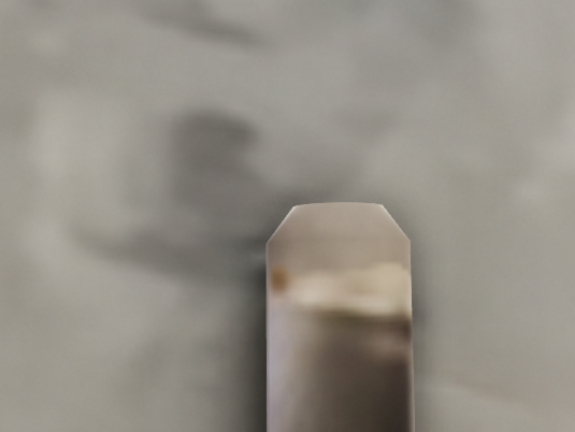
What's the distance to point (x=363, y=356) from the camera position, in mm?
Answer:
Depth: 88 millimeters.
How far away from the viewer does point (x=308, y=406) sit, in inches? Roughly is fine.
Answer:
Maybe 3 inches.
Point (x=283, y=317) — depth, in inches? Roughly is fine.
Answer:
Roughly 4 inches.
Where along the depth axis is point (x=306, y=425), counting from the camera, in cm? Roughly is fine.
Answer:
Point (x=306, y=425) sits about 9 centimeters away.
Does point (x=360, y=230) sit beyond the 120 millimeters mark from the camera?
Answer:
No.
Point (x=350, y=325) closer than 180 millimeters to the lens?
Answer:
Yes.
